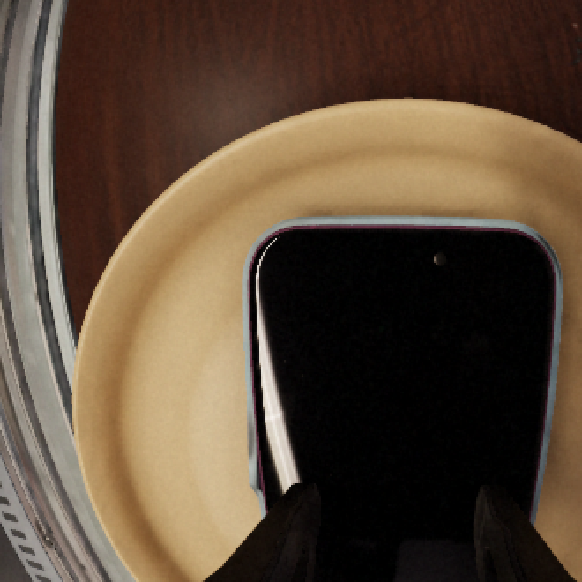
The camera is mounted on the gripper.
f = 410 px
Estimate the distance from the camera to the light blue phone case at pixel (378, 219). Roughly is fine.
~9 centimeters.
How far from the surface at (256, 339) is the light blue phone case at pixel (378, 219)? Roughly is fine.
~4 centimeters.
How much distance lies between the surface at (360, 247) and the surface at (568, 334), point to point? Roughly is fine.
~6 centimeters.
